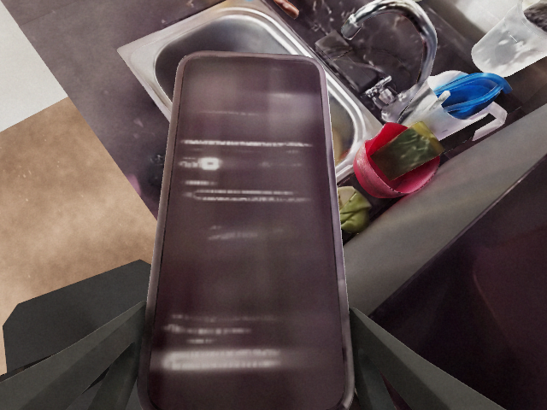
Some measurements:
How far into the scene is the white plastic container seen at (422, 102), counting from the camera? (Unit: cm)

Depth: 42.4 cm.

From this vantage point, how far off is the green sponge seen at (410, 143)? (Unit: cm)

It's roughly 44.4 cm from the lens.

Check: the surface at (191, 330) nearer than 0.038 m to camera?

no

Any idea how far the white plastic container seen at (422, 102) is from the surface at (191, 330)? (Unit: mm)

Roughly 485 mm.

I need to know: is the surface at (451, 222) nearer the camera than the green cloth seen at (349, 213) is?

yes

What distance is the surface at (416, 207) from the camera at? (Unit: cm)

33.3 cm from the camera.

